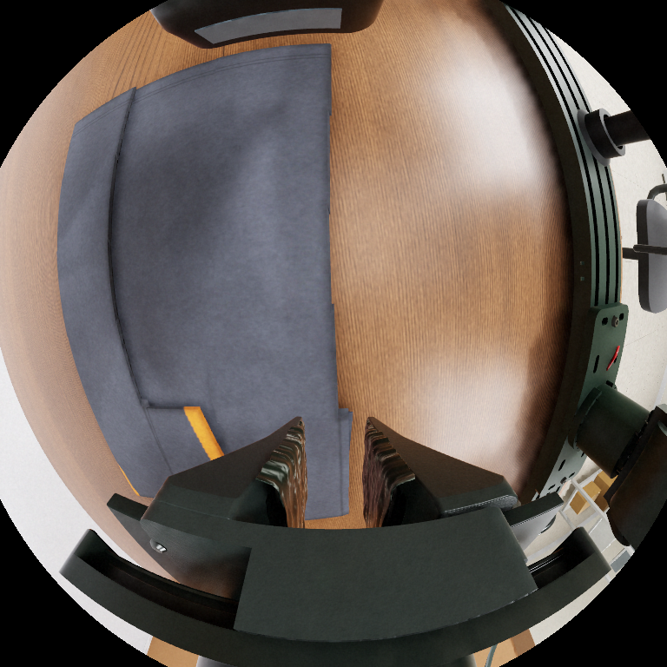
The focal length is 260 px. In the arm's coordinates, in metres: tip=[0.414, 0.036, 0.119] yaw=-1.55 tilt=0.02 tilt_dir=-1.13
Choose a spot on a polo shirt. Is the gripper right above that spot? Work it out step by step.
Polo shirt: at (231, 362)
Going straight down, the gripper lands at: (333, 385)
Offset right in the picture ≈ -0.065 m
Offset up in the picture ≈ 0.013 m
Picture right, in the arm's axes = (cos(yaw), sin(yaw)) = (cos(-1.55), sin(-1.55)) = (0.021, -1.000)
Picture up, in the arm's axes = (-sin(yaw), cos(yaw)) = (1.000, 0.021)
Move = offset right · picture right + offset up · picture up = -0.065 · (0.021, -1.000) + 0.013 · (1.000, 0.021) = (0.012, 0.065) m
New position = tip + move = (0.414, 0.036) + (0.012, 0.065) = (0.426, 0.101) m
Length of the move = √(0.012² + 0.065²) = 0.066 m
Lined up (within 0.02 m)? 0.066 ≥ 0.02, so no
